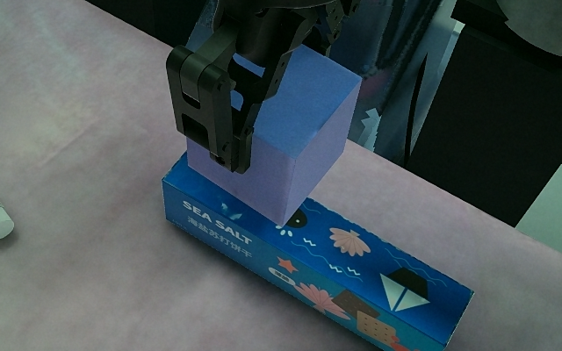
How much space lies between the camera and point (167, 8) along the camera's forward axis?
0.907 meters

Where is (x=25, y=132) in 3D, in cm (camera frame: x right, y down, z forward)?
(-19.6, -3.3, 54.6)

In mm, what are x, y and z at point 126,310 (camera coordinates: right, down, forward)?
(-103, 90, 475)

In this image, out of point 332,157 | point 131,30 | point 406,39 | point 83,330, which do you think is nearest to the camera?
point 332,157

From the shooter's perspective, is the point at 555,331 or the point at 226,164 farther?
the point at 555,331

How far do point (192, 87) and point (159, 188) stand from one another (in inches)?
9.61

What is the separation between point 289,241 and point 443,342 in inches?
4.40

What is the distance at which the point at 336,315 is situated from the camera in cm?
47.3

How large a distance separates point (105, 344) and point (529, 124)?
44.6 centimetres

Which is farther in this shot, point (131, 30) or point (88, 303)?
point (131, 30)

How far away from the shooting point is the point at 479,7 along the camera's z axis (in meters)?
0.631

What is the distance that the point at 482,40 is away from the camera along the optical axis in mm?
643

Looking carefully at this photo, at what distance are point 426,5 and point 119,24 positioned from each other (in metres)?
0.336

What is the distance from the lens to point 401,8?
71.1 cm

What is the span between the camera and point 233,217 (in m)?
0.459

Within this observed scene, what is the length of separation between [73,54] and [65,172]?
0.117m

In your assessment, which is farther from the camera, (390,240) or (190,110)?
(390,240)

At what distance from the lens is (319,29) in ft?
1.219

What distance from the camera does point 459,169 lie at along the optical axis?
78.6cm

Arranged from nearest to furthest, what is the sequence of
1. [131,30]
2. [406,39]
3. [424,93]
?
[131,30]
[406,39]
[424,93]

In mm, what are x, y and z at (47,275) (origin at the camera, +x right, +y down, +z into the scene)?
(-158, 68, 484)

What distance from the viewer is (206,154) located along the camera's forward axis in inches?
15.96

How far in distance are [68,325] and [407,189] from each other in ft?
0.866
